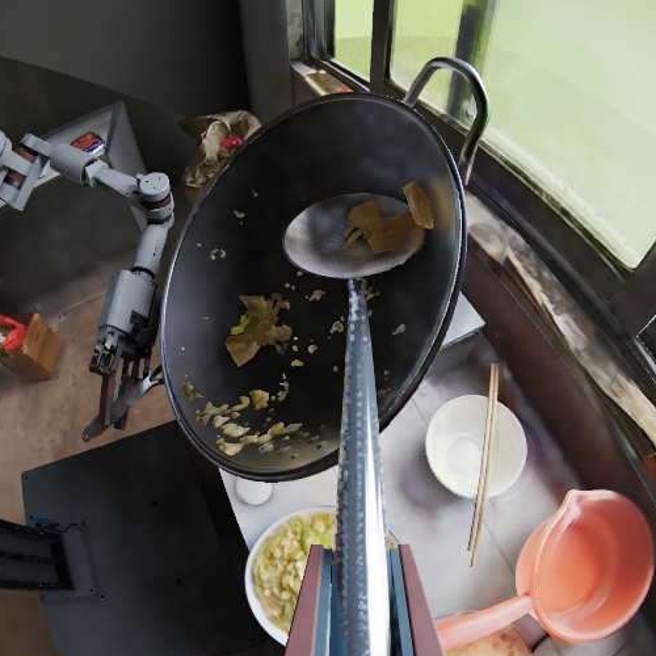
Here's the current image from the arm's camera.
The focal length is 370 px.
When you look at this picture and think about how far things are from the camera, which would you say is nearer, the window seen at <524, 248> or the long steel ladle seen at <368, 568>? Format: JSON
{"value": "long steel ladle"}
Can you tell how far the pink plastic dipper seen at <589, 541> is from the camera, in centimetres? Format: JSON
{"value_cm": 34.4}
How far off is the surface at <201, 538> from whoever took this picture, in centimetres? Format: JSON
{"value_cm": 67.1}
Depth check: which is nearer the camera, the surface at <198, 400> or the surface at <83, 147>? Format: JSON
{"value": "surface at <198, 400>"}
Measure how far the pink plastic dipper seen at <589, 541> and the window seen at <524, 248> are from each other. Answer in centimetres. Format: JSON
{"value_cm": 42.8}
need distance the surface at <201, 538> to the long steel ladle seen at <368, 568>
Answer in centimetres. Format: JSON
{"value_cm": 75.2}
what is distance of the surface at <306, 386> to the camera
Answer in centimetres. Format: JSON
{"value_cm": 36.8}
